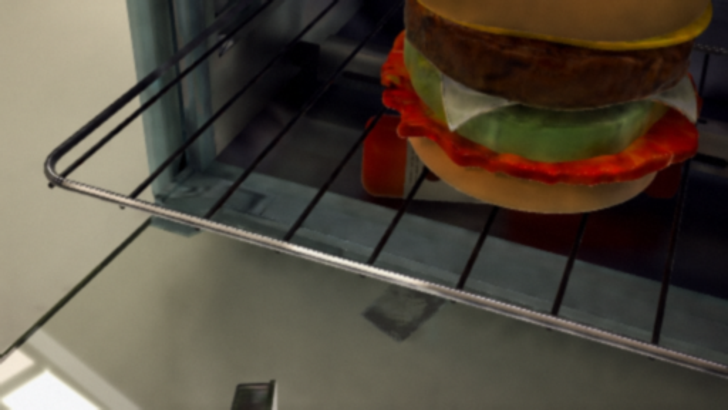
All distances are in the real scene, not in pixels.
How far is point [666, 237] from point [98, 23]?
=> around 33.1 cm
Pick the nearer of point [71, 71] and point [666, 237].
=> point [666, 237]
How far from the camera would you say point [71, 81] is?
=> around 42.4 cm
What's the distance from my viewpoint to point [438, 252]?
=> around 26.6 cm
